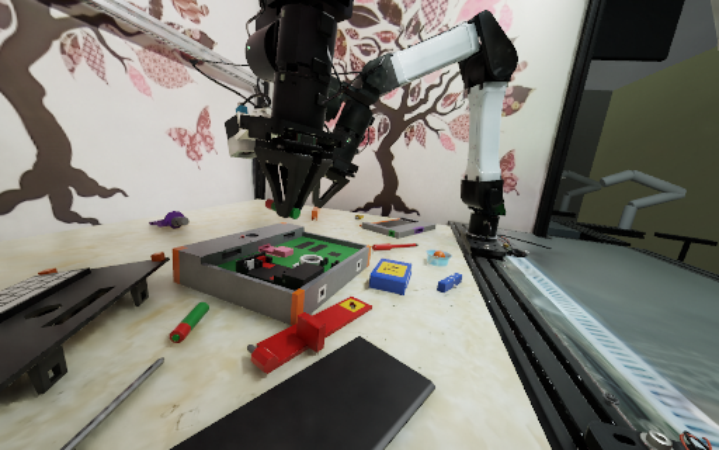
Query: So how far away from us is the red rectangular panel at [292, 346] in this picture? Roughly is fine.
Result: Approximately 24 centimetres.
Query: Out of the spot at [559, 342] and the spot at [87, 245], which one is the farther away?
Result: The spot at [87, 245].
Query: How distant is the blue block at [382, 279] from the red rectangular panel at [292, 346]? Roughly is fine.
Result: Approximately 16 centimetres.
Query: How far is the blue block at [382, 279] from where the picture was taken? Roughly is fine.
Result: Approximately 37 centimetres.
Query: Of the spot at [476, 291] and the spot at [502, 182], which is a longer way from the camera?
Result: The spot at [502, 182].
Query: How far is the spot at [187, 262] from where the picture was taken? Roughly is fine.
Result: Approximately 32 centimetres.
